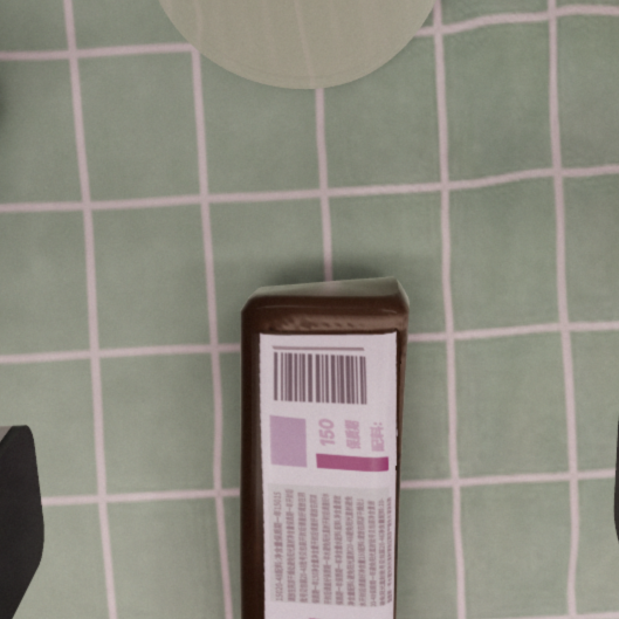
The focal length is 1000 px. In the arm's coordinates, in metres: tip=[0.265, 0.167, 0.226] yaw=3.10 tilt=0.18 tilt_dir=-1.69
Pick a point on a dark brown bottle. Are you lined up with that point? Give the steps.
Dark brown bottle: at (324, 337)
Going straight down, the gripper lands at: (315, 342)
Offset right in the image ≈ 0.003 m
Offset up in the image ≈ 0.001 m
Image right, in the arm's axes = (cos(yaw), sin(yaw)) = (cos(3.10), sin(3.10)) = (-0.999, 0.042)
Image up, in the arm's axes = (-sin(yaw), cos(yaw)) = (-0.042, -0.999)
Move = offset right × image right + offset up × image up = 0.003 × (-0.999, 0.042) + 0.001 × (-0.042, -0.999) = (-0.003, -0.001) m
New position = tip + move = (0.265, 0.167) + (-0.003, -0.001) = (0.262, 0.166) m
Distance to move = √((-0.003)² + (-0.001)²) = 0.003 m
Lined up (within 0.02 m)? 0.003 < 0.02, so yes
